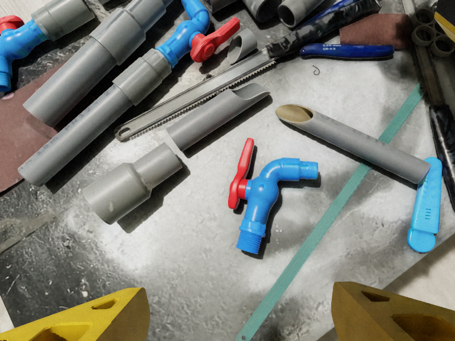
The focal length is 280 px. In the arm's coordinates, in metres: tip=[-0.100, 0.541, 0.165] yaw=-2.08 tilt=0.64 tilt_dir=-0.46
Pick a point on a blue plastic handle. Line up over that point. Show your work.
Blue plastic handle: at (423, 234)
Spot straight below the gripper: (246, 258)
Offset right in the image ≈ 0.158 m
Offset up in the image ≈ 0.017 m
Image right, in the arm's axes = (cos(yaw), sin(yaw)) = (cos(-2.08), sin(-2.08)) = (-0.487, -0.873)
Image up, in the arm's axes = (-sin(yaw), cos(yaw)) = (0.873, -0.487)
Move = offset right * image right + offset up * image up = 0.158 * (-0.487, -0.873) + 0.017 * (0.873, -0.487) = (-0.062, -0.146) m
Goal = tip + move = (-0.100, 0.541) + (-0.062, -0.146) = (-0.162, 0.395) m
Distance to move = sqrt((-0.062)^2 + (-0.146)^2) = 0.159 m
Lined up already (within 0.02 m)? 0.159 >= 0.02, so no
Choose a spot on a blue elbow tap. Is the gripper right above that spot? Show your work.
Blue elbow tap: at (261, 195)
Spot straight below the gripper: (246, 258)
Offset right in the image ≈ 0.016 m
Offset up in the image ≈ 0.055 m
Image right, in the arm's axes = (cos(yaw), sin(yaw)) = (cos(-2.08), sin(-2.08)) = (-0.487, -0.873)
Image up, in the arm's axes = (-sin(yaw), cos(yaw)) = (0.873, -0.487)
Move = offset right * image right + offset up * image up = 0.016 * (-0.487, -0.873) + 0.055 * (0.873, -0.487) = (0.040, -0.041) m
Goal = tip + move = (-0.100, 0.541) + (0.040, -0.041) = (-0.060, 0.500) m
Distance to move = sqrt(0.040^2 + (-0.041)^2) = 0.057 m
Lined up (within 0.02 m)? 0.057 >= 0.02, so no
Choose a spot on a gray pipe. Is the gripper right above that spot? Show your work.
Gray pipe: at (405, 170)
Spot straight below the gripper: (246, 258)
Offset right in the image ≈ 0.144 m
Offset up in the image ≈ 0.071 m
Image right, in the arm's axes = (cos(yaw), sin(yaw)) = (cos(-2.08), sin(-2.08)) = (-0.487, -0.873)
Image up, in the arm's axes = (-sin(yaw), cos(yaw)) = (0.873, -0.487)
Move = offset right * image right + offset up * image up = 0.144 * (-0.487, -0.873) + 0.071 * (0.873, -0.487) = (-0.008, -0.160) m
Goal = tip + move = (-0.100, 0.541) + (-0.008, -0.160) = (-0.108, 0.381) m
Distance to move = sqrt((-0.008)^2 + (-0.160)^2) = 0.160 m
Lined up (within 0.02 m)? 0.160 >= 0.02, so no
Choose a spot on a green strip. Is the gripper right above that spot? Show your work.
Green strip: at (339, 202)
Spot straight below the gripper: (246, 258)
Offset right in the image ≈ 0.090 m
Offset up in the image ≈ 0.049 m
Image right, in the arm's axes = (cos(yaw), sin(yaw)) = (cos(-2.08), sin(-2.08)) = (-0.487, -0.873)
Image up, in the arm's axes = (-sin(yaw), cos(yaw)) = (0.873, -0.487)
Move = offset right * image right + offset up * image up = 0.090 * (-0.487, -0.873) + 0.049 * (0.873, -0.487) = (-0.001, -0.102) m
Goal = tip + move = (-0.100, 0.541) + (-0.001, -0.102) = (-0.101, 0.439) m
Distance to move = sqrt((-0.001)^2 + (-0.102)^2) = 0.102 m
Lined up (within 0.02 m)? 0.102 >= 0.02, so no
